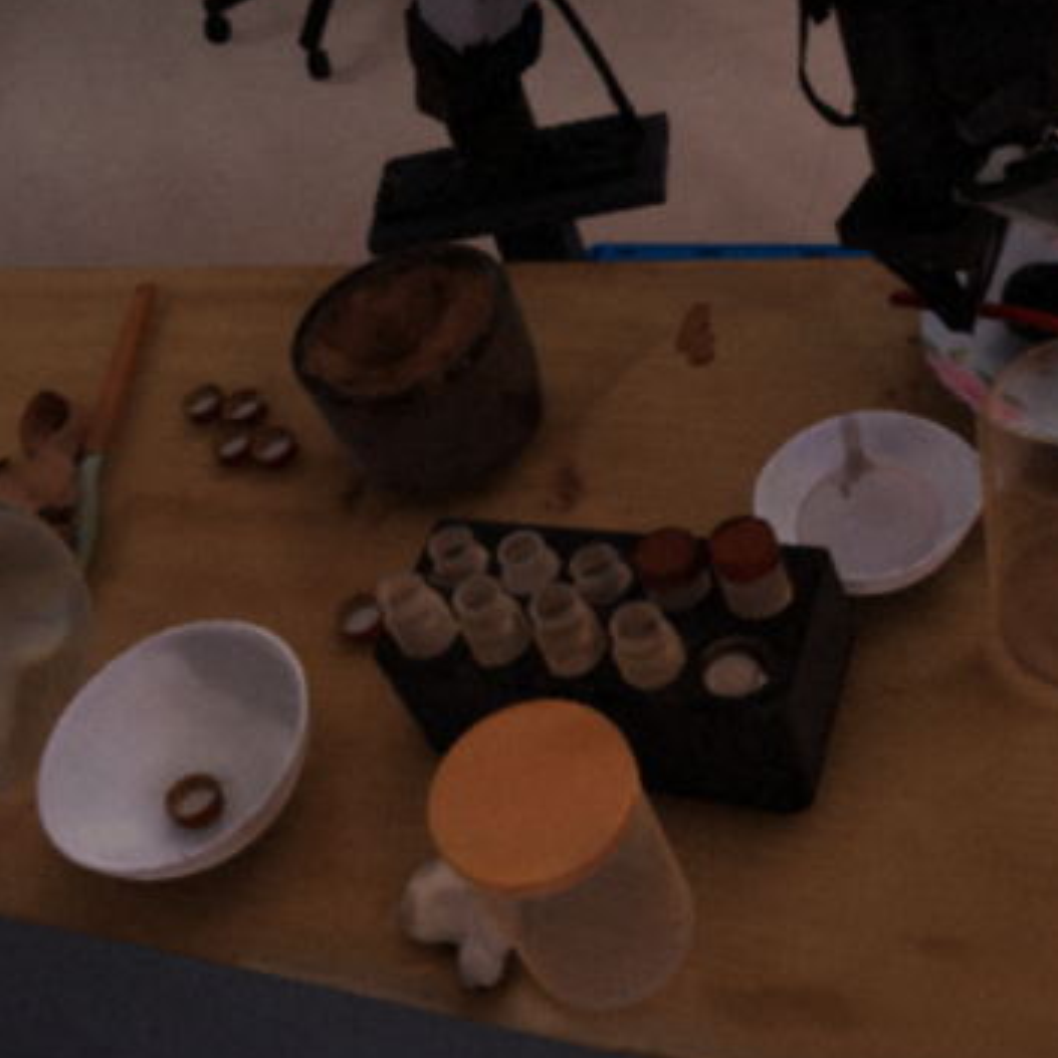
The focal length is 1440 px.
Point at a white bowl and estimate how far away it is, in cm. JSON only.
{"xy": [110, 815], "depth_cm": 76.0}
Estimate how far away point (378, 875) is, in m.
0.718
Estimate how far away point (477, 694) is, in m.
0.682
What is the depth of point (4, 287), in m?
1.178
